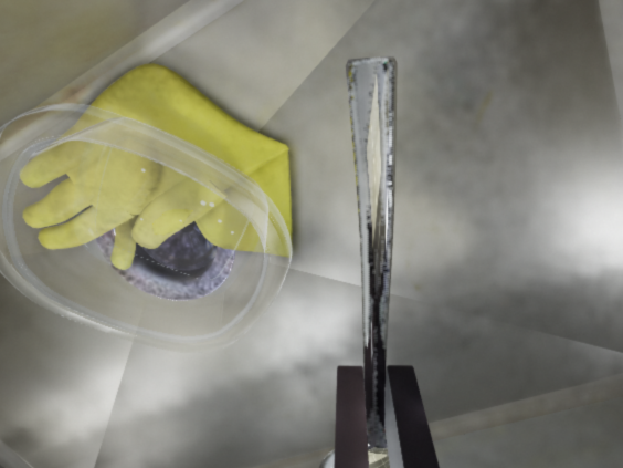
Operator: how far away is the spoon @ <380, 148> from the camera in this shot
Robot: 6.2 cm
Operator: Which is nearer in depth, pixel <259, 465> or pixel <330, 151>?
Robot: Pixel <330, 151>
Operator: From the camera, how far is pixel <515, 169>?
Robot: 21.4 cm
Operator: depth check: pixel <192, 80> beyond pixel <78, 33>?
Robot: Yep
